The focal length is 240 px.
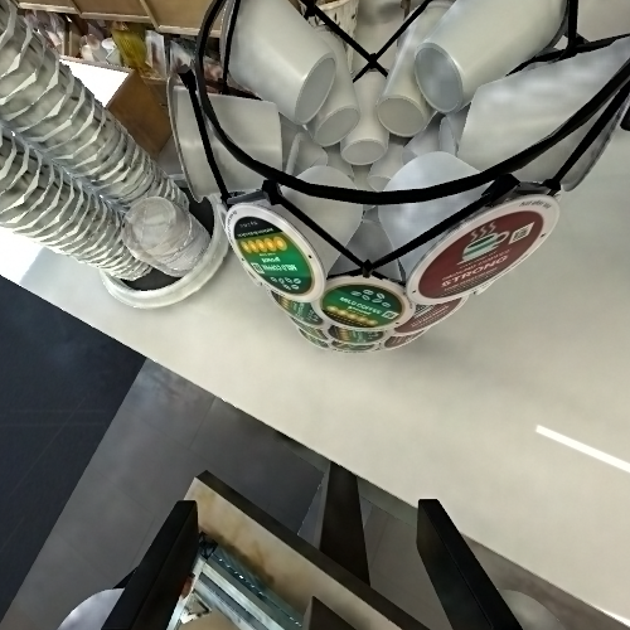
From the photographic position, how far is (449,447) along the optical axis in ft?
0.95

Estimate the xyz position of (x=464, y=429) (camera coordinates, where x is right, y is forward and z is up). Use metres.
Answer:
(0.169, 0.293, -0.129)

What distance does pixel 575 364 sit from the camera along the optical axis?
0.972 feet

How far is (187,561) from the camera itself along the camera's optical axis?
0.08 m

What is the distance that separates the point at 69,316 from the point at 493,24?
2043mm

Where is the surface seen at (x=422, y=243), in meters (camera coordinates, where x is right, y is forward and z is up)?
(0.034, 0.079, 0.023)

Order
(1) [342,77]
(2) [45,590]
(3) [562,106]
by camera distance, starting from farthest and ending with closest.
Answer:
(2) [45,590], (1) [342,77], (3) [562,106]

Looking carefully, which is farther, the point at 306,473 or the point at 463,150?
the point at 306,473

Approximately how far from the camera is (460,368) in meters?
0.31

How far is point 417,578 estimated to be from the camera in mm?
968

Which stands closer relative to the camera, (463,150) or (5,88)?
(463,150)

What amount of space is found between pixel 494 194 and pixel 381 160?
174mm

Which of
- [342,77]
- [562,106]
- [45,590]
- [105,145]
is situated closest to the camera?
[562,106]

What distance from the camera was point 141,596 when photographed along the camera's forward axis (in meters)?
0.06

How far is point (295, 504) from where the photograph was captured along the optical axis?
3.473ft

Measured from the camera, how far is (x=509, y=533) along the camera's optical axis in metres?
0.27

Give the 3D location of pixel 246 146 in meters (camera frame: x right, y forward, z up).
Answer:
(-0.032, 0.104, 0.076)

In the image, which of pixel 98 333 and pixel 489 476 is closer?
pixel 489 476

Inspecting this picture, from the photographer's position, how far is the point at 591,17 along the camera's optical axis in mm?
296

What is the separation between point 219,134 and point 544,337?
0.39 m

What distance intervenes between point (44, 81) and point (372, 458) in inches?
19.41

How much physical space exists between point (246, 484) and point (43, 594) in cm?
108.5

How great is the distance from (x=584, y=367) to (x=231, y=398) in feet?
1.39
